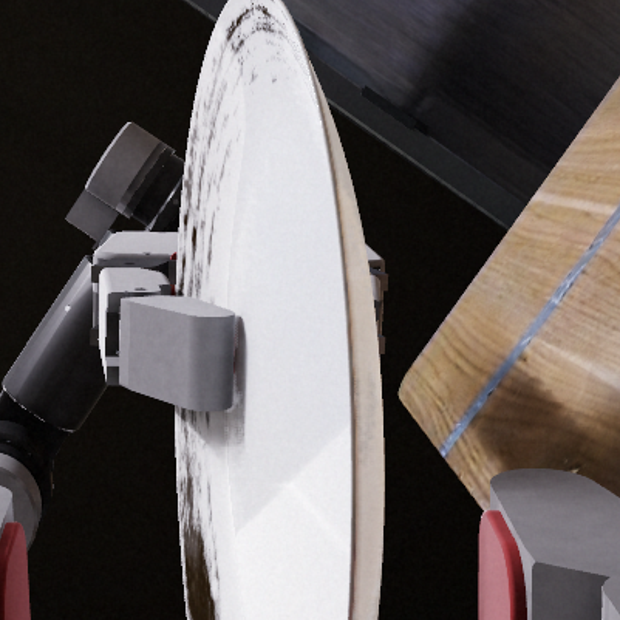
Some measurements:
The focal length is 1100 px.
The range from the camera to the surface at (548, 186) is 39.7 inches.
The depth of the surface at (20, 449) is 28.8 inches.
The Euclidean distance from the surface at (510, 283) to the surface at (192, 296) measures 21.0 inches.
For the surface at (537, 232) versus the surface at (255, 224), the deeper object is the surface at (537, 232).
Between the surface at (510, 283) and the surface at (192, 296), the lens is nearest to the surface at (192, 296).
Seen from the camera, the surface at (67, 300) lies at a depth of 30.3 inches.
